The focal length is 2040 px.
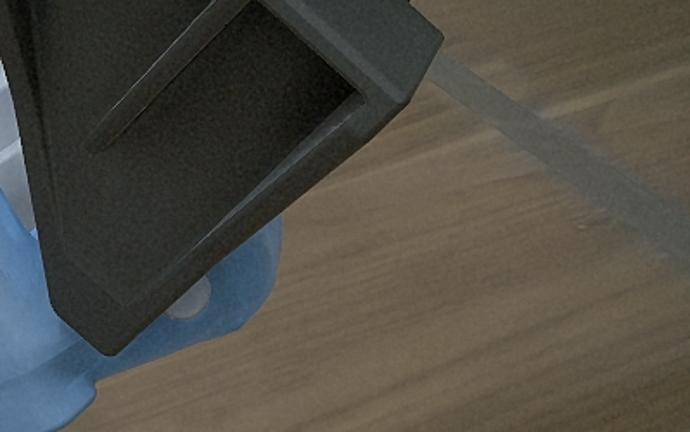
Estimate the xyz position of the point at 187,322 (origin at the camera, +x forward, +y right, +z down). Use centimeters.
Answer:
(31.0, -2.4, 1.6)

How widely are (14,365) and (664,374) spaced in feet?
1.146

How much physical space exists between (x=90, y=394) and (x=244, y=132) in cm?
6.2

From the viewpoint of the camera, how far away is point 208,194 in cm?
28.2

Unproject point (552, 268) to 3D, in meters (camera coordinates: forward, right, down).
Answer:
(0.667, 0.067, 0.017)

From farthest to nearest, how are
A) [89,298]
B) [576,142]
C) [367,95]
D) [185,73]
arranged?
[576,142] → [89,298] → [185,73] → [367,95]

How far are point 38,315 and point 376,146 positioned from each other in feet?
1.410

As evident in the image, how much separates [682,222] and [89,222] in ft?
1.410

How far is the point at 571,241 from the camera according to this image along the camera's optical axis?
681 millimetres

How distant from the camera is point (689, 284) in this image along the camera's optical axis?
0.662 m

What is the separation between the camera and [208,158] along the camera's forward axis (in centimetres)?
27.9

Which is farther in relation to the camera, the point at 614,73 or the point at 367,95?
the point at 614,73

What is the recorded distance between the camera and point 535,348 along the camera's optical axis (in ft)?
2.070

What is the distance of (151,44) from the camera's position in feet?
0.892

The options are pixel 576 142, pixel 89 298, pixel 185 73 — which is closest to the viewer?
pixel 185 73

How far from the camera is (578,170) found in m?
0.719

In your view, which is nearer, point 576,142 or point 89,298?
point 89,298

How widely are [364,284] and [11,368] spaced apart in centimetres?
35.6

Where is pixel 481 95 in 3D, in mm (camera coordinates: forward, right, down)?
(761, 51, -45)

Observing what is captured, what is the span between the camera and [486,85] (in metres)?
0.768

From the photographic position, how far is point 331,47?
244 mm

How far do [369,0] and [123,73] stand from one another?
4.0 centimetres
